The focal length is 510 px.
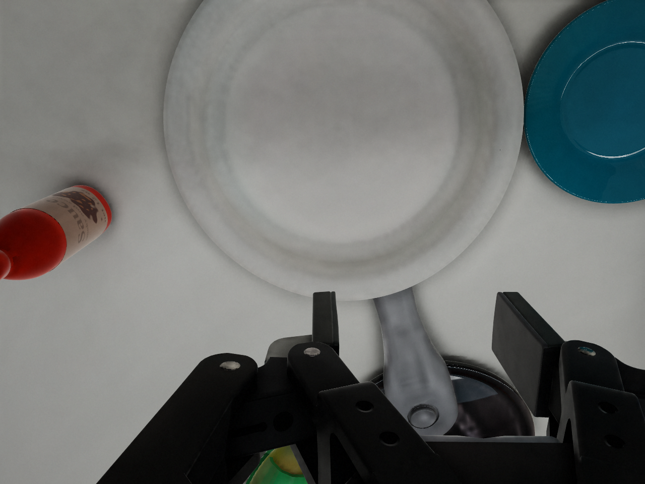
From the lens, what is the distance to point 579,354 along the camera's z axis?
123mm

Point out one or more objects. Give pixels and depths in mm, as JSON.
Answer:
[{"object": "red sauce bottle", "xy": [49, 245], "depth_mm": 229}]

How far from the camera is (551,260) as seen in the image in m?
0.286

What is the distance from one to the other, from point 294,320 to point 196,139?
0.119m

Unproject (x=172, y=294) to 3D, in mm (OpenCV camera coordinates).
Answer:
(-90, 32, 309)

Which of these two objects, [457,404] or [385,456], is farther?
[457,404]

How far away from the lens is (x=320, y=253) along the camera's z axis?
0.288 meters

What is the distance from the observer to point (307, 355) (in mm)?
122

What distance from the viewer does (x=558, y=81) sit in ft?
0.826

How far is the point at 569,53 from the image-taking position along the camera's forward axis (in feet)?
0.806

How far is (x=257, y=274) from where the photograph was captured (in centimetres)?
28.1

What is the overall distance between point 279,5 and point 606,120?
17.2cm

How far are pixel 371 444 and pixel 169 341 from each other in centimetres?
25.6

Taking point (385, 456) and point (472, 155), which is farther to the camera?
point (472, 155)

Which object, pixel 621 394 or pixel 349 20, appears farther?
pixel 349 20

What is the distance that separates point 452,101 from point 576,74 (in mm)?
60

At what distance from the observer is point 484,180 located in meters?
0.256

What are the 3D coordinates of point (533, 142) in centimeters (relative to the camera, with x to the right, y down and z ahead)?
(10.6, -5.0, 25.7)
